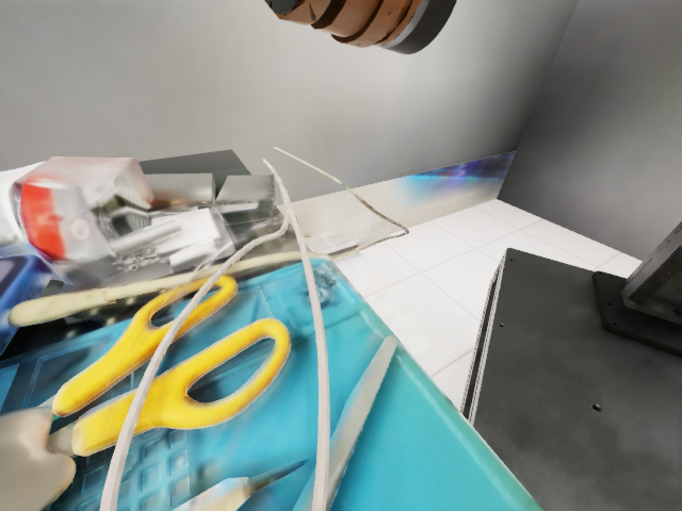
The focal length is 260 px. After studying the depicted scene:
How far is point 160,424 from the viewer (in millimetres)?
81

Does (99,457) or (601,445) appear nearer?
(99,457)

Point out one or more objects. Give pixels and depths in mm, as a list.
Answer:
- precision screwdriver (225, 494): 69 mm
- yellow scissors (156, 413): 82 mm
- grey rectangular box (174, 188): 215 mm
- thin grey cable (160, 352): 93 mm

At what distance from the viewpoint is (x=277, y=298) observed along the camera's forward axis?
0.13m

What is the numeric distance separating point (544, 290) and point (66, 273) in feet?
2.46

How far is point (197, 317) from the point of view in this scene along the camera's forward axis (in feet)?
0.38

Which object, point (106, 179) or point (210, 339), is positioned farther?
point (106, 179)

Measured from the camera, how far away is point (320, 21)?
0.734 feet

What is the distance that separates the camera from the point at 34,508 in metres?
0.07

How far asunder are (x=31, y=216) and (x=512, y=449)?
51.7 cm

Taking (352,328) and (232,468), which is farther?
(352,328)

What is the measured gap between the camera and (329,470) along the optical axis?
0.253 ft

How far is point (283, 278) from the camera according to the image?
0.15 m

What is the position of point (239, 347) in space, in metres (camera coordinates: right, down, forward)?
(-0.041, 0.037, 0.104)

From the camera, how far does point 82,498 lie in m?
0.07

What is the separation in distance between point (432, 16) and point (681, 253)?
21.10 inches

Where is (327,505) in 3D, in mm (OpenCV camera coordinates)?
(-4, 69, 71)

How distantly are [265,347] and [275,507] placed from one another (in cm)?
5.2
